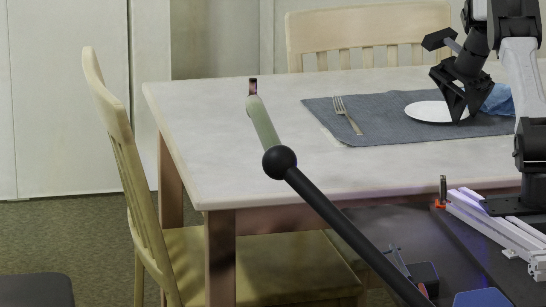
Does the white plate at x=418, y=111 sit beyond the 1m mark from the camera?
yes
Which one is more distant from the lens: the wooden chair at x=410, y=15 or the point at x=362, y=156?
The wooden chair at x=410, y=15, by depth.
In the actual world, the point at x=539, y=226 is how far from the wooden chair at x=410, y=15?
About 1.15m.
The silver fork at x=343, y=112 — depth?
Estimated at 3.23m.
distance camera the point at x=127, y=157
Looks like 2.90m.
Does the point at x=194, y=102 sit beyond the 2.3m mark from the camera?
yes
